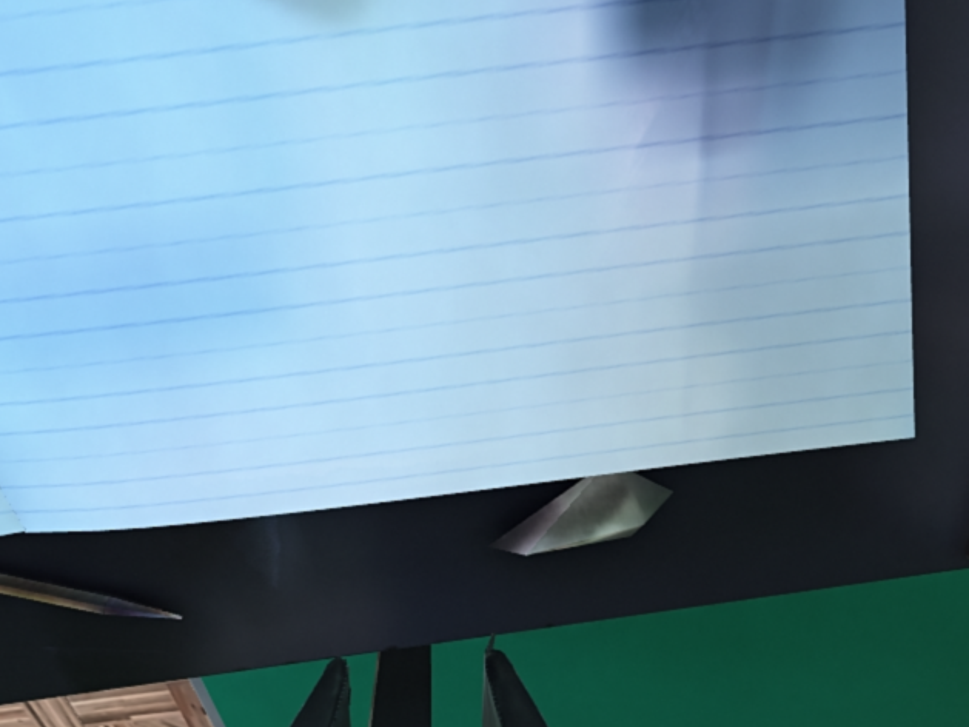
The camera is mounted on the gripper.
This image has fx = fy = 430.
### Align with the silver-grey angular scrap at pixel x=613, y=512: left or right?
right

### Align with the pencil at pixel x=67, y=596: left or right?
left

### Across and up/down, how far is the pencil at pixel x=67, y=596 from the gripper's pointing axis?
left by 13.6 cm / down by 3.9 cm

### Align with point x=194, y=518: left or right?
left

